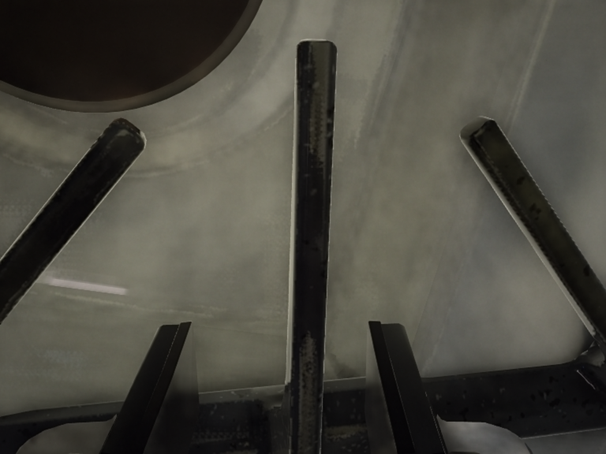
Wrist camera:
For alignment with pixel (569,367), the direction of travel is right.
The fingertips will meet pixel (525,251) after a gripper-frame move of 6.3 cm to the right, 0.6 cm up and 4.6 cm forward.
Counting only the direction the gripper points, pixel (413,222) is ahead of the jaw tips by 5.2 cm.
I need to move sideways to line up with pixel (413,222), and the move is 3.4 cm to the right.
Counting only the direction the gripper points, pixel (569,367) is ahead of the jaw tips by 4.8 cm.
From the hand camera's perspective, pixel (413,222) is offset from the gripper centerline by 1.2 cm up.
In the gripper's camera frame, the direction toward pixel (569,367) is down.
